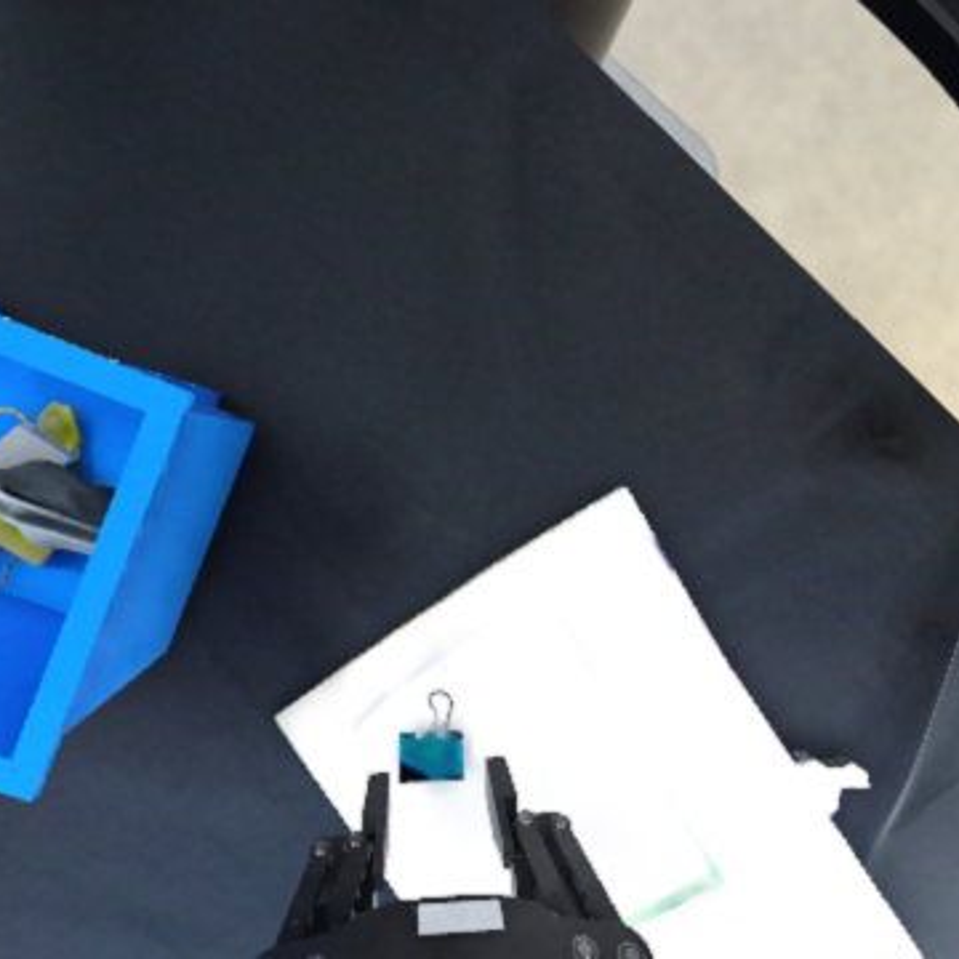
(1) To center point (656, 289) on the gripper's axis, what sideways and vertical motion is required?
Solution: Right 9.5 centimetres, up 18.5 centimetres.
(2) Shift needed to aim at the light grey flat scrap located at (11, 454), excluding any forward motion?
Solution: Left 15.7 centimetres, up 11.8 centimetres.
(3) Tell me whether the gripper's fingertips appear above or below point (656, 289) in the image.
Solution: Below.
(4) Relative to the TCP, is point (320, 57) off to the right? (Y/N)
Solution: N.
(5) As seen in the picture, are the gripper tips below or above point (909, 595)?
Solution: Below.
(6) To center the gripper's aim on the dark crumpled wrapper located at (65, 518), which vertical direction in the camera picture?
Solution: Up.
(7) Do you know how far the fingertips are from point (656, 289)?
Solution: 21.3 centimetres.
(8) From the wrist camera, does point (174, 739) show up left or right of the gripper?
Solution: Left.
